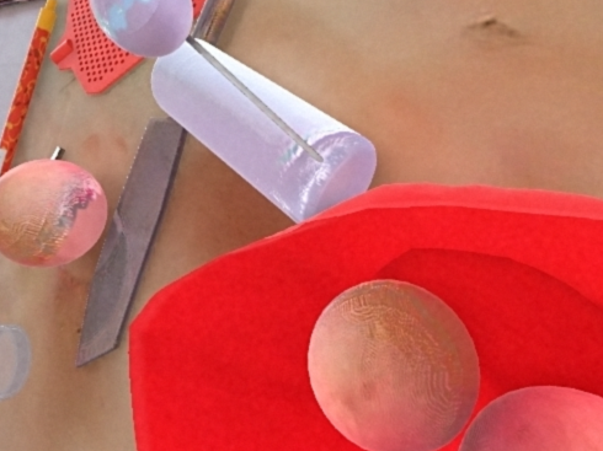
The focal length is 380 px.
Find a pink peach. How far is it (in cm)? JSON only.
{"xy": [41, 214], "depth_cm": 23.2}
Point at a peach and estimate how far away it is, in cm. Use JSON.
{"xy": [368, 356], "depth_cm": 12.7}
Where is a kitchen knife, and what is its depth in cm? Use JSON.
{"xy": [151, 199], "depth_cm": 26.3}
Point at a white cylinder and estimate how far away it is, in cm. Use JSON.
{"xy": [263, 124], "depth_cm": 18.0}
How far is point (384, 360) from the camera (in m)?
0.125
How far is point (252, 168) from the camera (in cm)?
18.6
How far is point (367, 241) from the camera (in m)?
0.180
